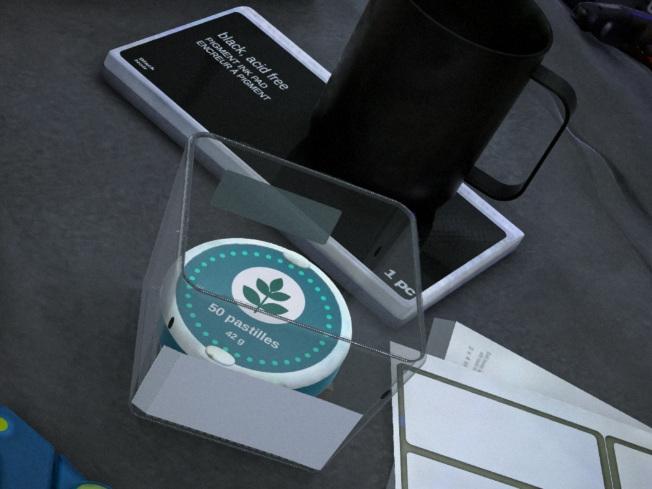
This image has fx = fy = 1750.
Q: What distance is the black mug at <455, 79> from the camera at (centimeters)?
A: 76.8 cm
Q: Could you estimate how far the spot at pixel <32, 137> is from the camera (centimeters)?
A: 77.8 cm
Q: Which sits in front relative to the camera, the spot at pixel <92, 74> or the clear box at <226, 389>?
A: the clear box at <226, 389>
Q: Depth check: is the spot at pixel <279, 109> in front of the spot at pixel <616, 103> from the camera's point of view? Answer yes or no.
A: yes
Q: quick q: the spot at pixel <59, 447> farther from cam than the spot at pixel <576, 458>? Answer yes or no.
A: no
Q: Range to the spot at pixel <497, 277> (centimeters)?
A: 85.6 cm
